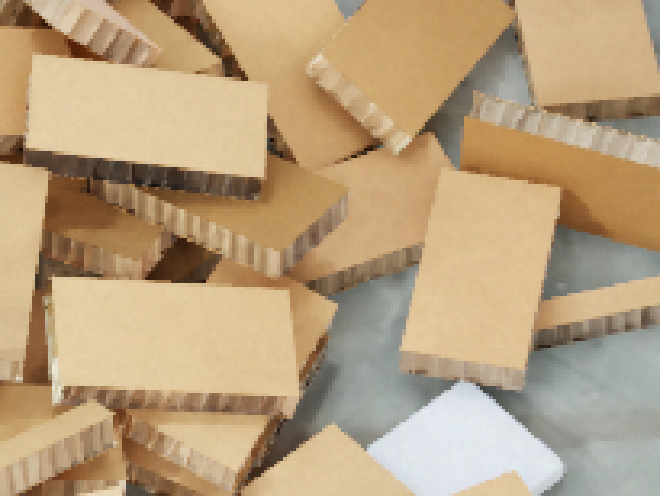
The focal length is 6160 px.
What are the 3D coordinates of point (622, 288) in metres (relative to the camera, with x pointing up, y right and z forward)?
(-0.030, 0.221, 4.658)

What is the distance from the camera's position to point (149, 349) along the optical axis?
4.504 m

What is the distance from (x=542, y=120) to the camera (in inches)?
183.92

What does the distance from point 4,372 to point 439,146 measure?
452 millimetres

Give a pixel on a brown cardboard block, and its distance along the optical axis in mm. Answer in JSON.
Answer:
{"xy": [468, 333], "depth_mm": 4592}

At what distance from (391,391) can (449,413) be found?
0.057m

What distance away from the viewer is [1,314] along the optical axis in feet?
14.687

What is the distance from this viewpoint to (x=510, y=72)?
4825 millimetres

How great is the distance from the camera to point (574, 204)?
15.431ft

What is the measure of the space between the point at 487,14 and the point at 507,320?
320 millimetres

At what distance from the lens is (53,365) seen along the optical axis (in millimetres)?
4500

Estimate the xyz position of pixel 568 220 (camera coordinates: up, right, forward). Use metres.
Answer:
(0.021, 0.182, 4.720)

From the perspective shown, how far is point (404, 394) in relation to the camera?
4.619m

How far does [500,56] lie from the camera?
15.863ft
